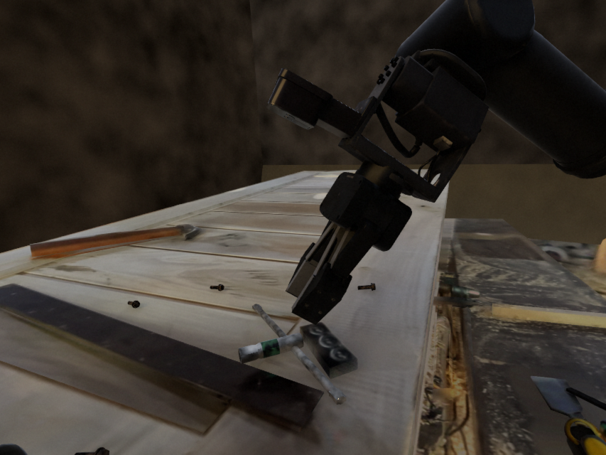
Question: the camera and the dark rectangular block located at (327, 341) less than 70 centimeters apart?
1. No 2. Yes
Answer: 2.

Question: what is distance between the wooden strip located at (545, 316) and the spot at pixel (545, 312)
Answer: 0.8 centimeters

Question: Where along the depth axis is the spot at pixel (434, 75), counting from the camera?
1. 30.3 centimeters 2. 72.8 centimeters 3. 46.9 centimeters 4. 19.5 centimeters
Answer: 1.

Question: Where along the depth axis is the wooden strip located at (545, 316), counting from the camera?
1. 52.3 centimeters 2. 75.2 centimeters 3. 36.3 centimeters
Answer: 2.

Question: How much distance separates the camera from the spot at pixel (590, 130)?
1. 105.7 centimeters 2. 34.8 centimeters 3. 50.4 centimeters 4. 73.0 centimeters
Answer: 2.

Question: Tell me the distance from the viewpoint to the spot at pixel (437, 166).
1. 140.8 centimeters 2. 69.3 centimeters 3. 16.8 centimeters 4. 34.1 centimeters
Answer: 4.

Question: Based on this photo, what's the distance between the dark rectangular block located at (327, 341) and the spot at pixel (437, 166)?
1. 3.9 centimeters 2. 20.3 centimeters 3. 6.8 centimeters 4. 11.8 centimeters
Answer: 2.

